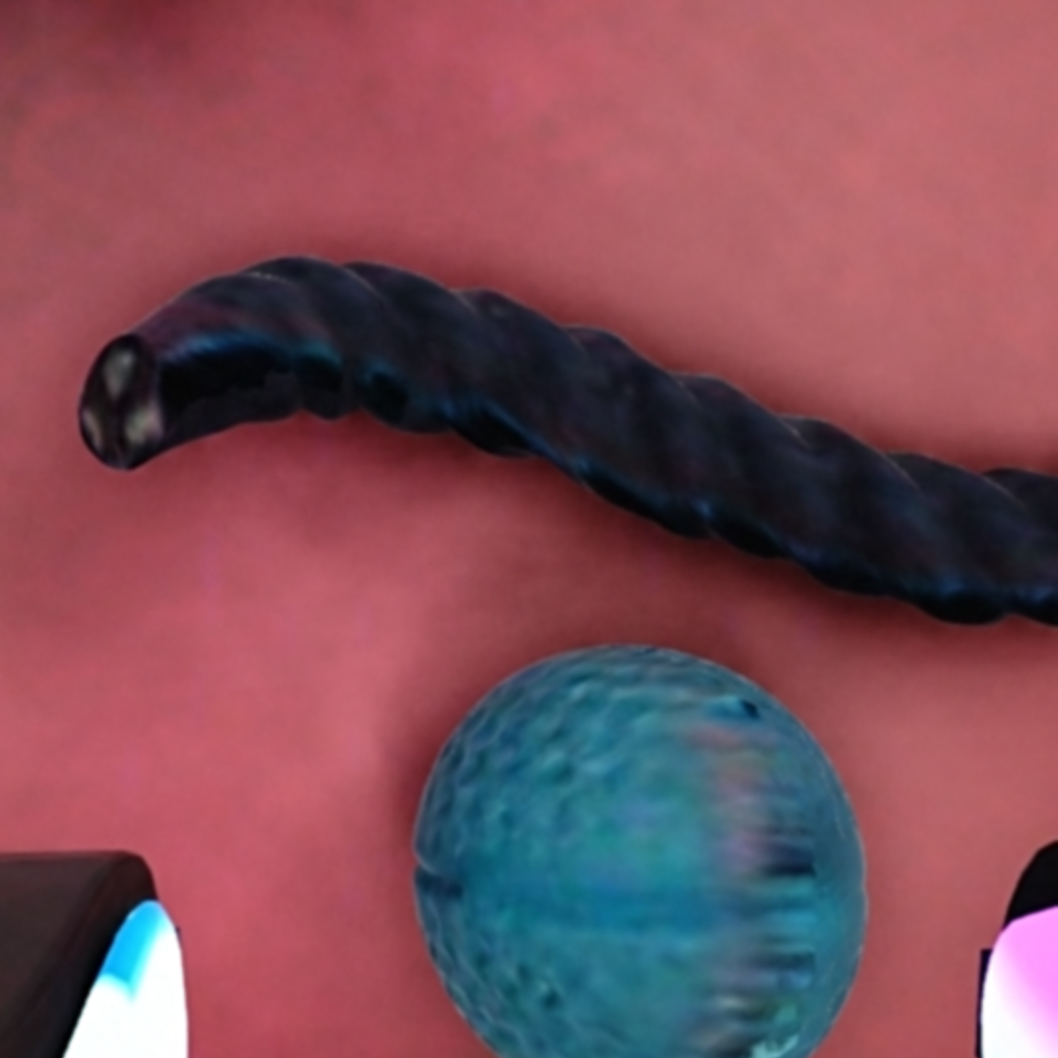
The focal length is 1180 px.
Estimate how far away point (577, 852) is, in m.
0.093
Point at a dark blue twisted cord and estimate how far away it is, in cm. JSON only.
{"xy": [640, 436], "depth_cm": 11.2}
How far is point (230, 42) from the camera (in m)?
0.124
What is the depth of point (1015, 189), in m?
0.125
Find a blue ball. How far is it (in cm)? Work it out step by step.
Pixel: (573, 860)
Edges: (414, 870), (865, 870)
Span in the image = 865 - 414 = 451 px
Real span ~ 3.9 cm
Depth = focal length * real span / span in the image = 1180 * 3.9 / 451 = 10.2 cm
